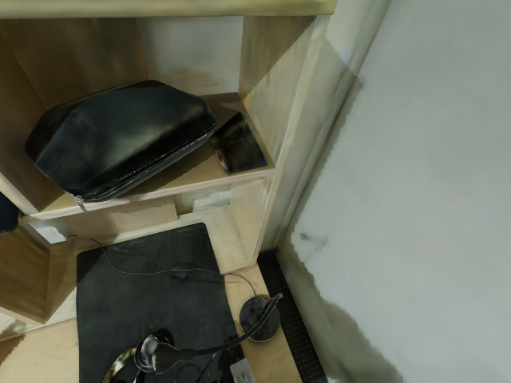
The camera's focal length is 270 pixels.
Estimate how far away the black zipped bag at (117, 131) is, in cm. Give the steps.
Physical span ~ 22.2 cm
Opposite edges: (44, 175), (186, 91)
Apparent span = sqrt((186 - 44)**2 + (175 - 91)**2) = 165 px
Depth = focal length * physical span / apparent span = 270 * 22.2 / 165 = 36.3 cm
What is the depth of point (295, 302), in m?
1.568
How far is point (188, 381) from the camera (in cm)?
67.9
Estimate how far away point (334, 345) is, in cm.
121.3
